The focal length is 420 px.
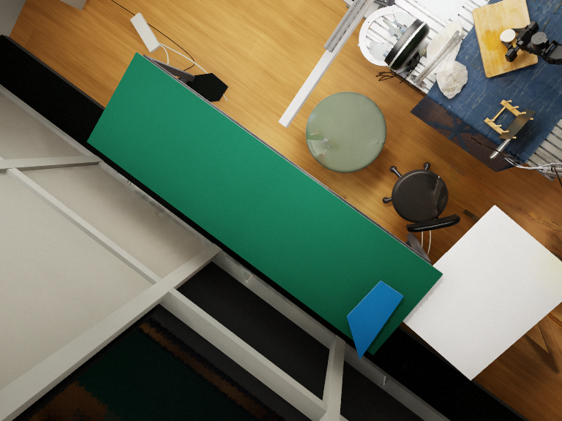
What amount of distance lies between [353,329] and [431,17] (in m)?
1.702

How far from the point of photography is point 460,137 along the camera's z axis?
231.5cm

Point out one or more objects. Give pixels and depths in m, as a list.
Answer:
- wooden rack (495, 127): 2.101 m
- black seat (418, 187): 2.506 m
- cleaver knife (513, 130): 2.046 m
- table (456, 313): 2.318 m

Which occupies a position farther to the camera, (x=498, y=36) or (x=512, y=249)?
(x=512, y=249)

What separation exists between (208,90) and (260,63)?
42.8 cm

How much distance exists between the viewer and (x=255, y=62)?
3009mm

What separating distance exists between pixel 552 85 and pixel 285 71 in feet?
5.372

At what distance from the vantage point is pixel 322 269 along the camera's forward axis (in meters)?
2.394

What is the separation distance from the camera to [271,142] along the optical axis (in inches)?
121.15

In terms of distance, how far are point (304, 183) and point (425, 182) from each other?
743 millimetres

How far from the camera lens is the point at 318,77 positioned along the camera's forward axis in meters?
1.437

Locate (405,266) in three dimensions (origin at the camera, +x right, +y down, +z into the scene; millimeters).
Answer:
(684, 307, 2305)

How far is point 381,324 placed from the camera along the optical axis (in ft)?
7.750

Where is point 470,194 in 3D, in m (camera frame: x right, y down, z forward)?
(1.298, -0.108, 2.884)

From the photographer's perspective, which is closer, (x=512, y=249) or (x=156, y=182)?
(x=512, y=249)

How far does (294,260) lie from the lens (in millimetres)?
2416

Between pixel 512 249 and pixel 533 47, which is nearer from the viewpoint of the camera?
pixel 533 47

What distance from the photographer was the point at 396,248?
2.299m
